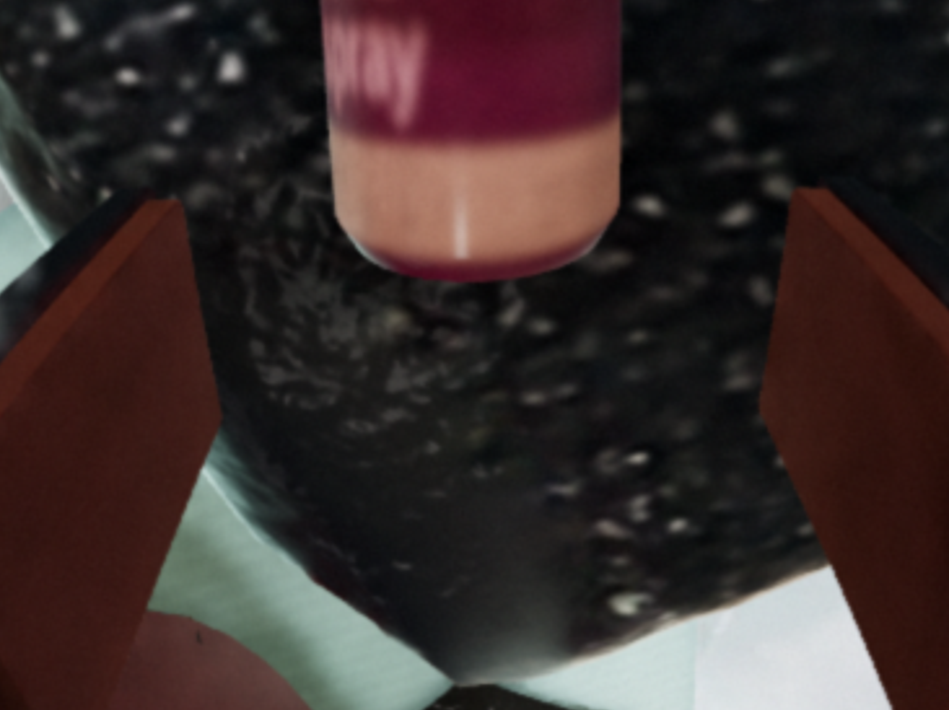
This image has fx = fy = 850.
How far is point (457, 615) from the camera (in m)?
0.142
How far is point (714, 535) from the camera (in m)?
0.135
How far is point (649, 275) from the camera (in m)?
0.113
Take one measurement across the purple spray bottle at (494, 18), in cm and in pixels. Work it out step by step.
Real size ~ 2.8 cm
Opposite edges: (322, 18), (619, 18)
Size in the image = 619 - 322 = 297 px
